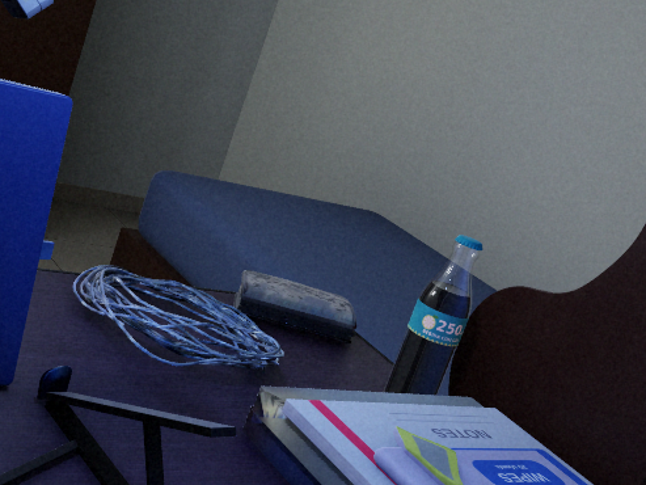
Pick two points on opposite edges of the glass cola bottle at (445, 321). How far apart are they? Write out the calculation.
True size ≈ 5.4 cm
Endpoints: (414, 309), (463, 329)
Apparent size = sqrt((463 - 414)^2 + (329 - 309)^2) = 53 px
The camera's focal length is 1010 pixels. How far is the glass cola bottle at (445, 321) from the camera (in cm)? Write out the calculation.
Depth = focal length * true size / apparent size = 1010 * 5.4 / 53 = 102.9 cm
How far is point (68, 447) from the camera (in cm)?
73.9
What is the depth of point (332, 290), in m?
2.325
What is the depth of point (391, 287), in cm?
252.9
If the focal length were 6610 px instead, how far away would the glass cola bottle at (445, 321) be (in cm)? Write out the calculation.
Depth = focal length * true size / apparent size = 6610 * 5.4 / 53 = 673.5 cm
